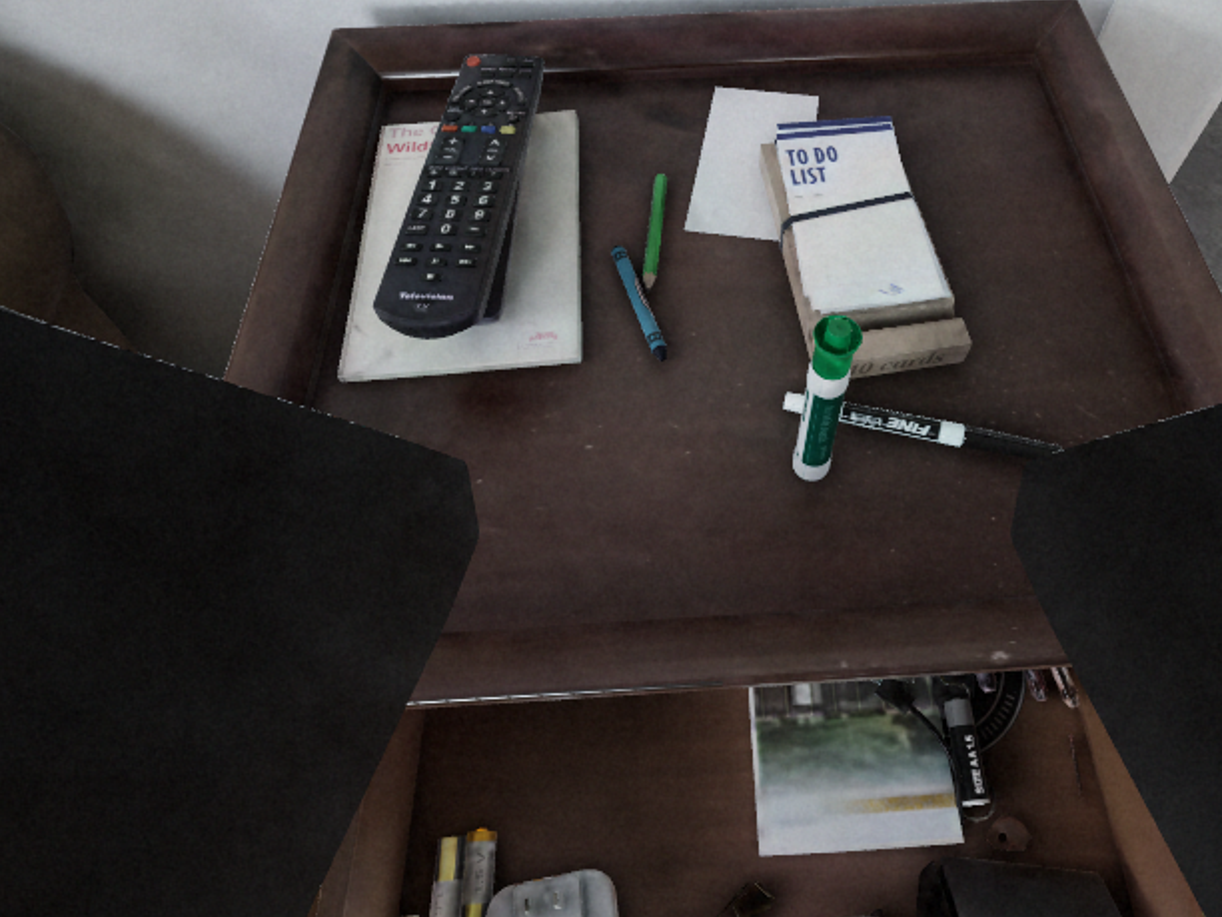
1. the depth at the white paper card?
498 millimeters.
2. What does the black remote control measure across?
Roughly 50 millimeters.
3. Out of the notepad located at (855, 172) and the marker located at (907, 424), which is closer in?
The marker, by the look of it.
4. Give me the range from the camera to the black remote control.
Depth: 444 millimeters.
